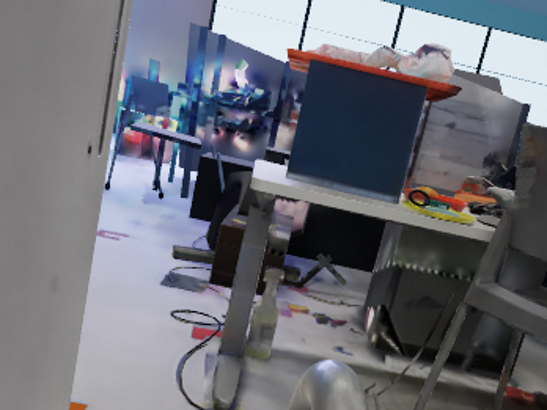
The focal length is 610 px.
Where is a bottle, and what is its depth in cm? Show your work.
Position in the image: (264, 329)
Edges: (257, 358), (275, 267)
Apparent size = √((275 − 257)² + (358 − 267)²) = 93 px
True size ≈ 28.2 cm
Distance = focal length × true size / apparent size = 610 × 28.2 / 93 = 185.0 cm
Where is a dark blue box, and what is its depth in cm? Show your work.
Position in the image: (354, 110)
Edges: (341, 191), (369, 72)
Apparent size = √((369 − 341)² + (191 − 72)²) = 122 px
True size ≈ 26.8 cm
Distance = focal length × true size / apparent size = 610 × 26.8 / 122 = 134.0 cm
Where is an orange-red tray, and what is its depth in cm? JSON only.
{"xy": [294, 58], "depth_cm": 142.1}
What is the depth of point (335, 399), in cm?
19.8
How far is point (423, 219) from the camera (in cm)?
134.9
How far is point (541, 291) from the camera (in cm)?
157.3
